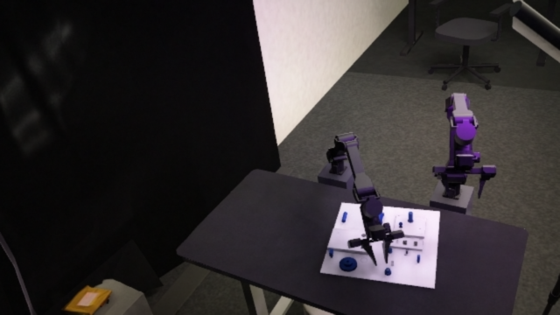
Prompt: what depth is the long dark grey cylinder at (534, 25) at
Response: 1.22 m

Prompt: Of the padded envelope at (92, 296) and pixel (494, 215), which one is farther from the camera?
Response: pixel (494, 215)

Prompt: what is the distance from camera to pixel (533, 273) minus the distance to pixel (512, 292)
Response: 1.09 m

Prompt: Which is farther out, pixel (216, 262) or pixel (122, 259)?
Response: pixel (122, 259)

